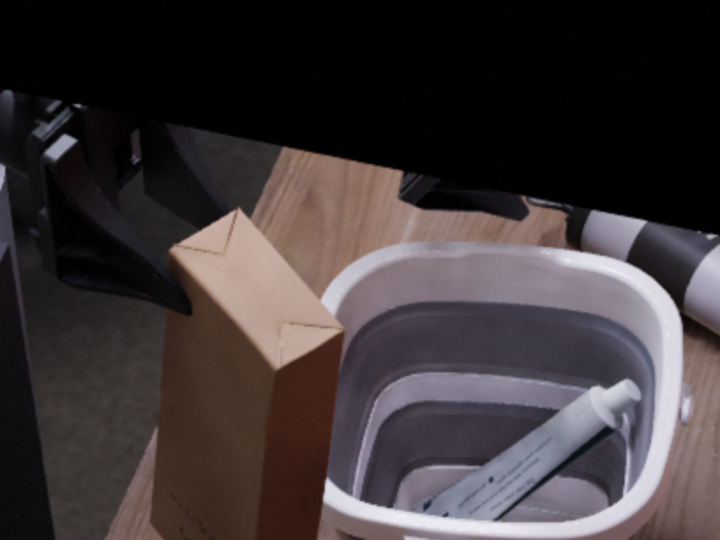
Camera distance of the brown cardboard packing box @ (251, 406)? In cm, please. Answer in a sentence.
The brown cardboard packing box @ (251, 406) is at a depth of 240 cm.
Camera distance of the white toothpaste tube @ (551, 456)? In cm, please. Answer in a sentence.
The white toothpaste tube @ (551, 456) is at a depth of 284 cm.
Camera distance of pixel (447, 352)? In cm, please. Answer in a sentence.
Pixel (447, 352) is at a depth of 287 cm.
Camera distance of pixel (703, 427)? In cm, please. Answer in a sentence.
Pixel (703, 427) is at a depth of 298 cm.
Camera distance of pixel (487, 463)? In cm, please. Answer in a sentence.
Pixel (487, 463) is at a depth of 289 cm.
Camera distance of pixel (410, 94)? In cm, please. Answer in a sentence.
Pixel (410, 94) is at a depth of 101 cm.
Camera distance of pixel (262, 389)? In cm, please. Answer in a sentence.
Looking through the camera, pixel (262, 389) is about 238 cm away.
